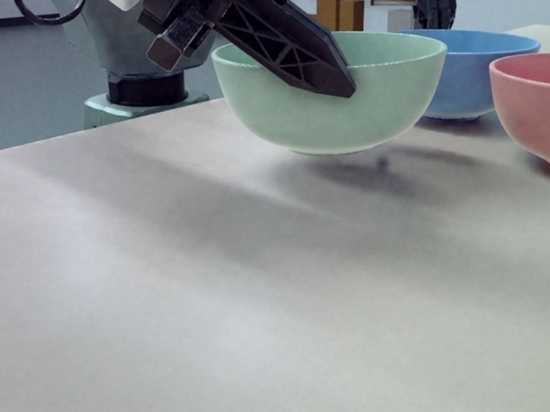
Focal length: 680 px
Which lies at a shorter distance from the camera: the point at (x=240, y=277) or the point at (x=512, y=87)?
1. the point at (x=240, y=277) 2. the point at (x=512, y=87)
1
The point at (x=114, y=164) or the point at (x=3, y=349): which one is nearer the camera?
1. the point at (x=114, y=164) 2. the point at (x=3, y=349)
2
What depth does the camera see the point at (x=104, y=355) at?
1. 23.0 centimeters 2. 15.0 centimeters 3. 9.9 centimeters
1
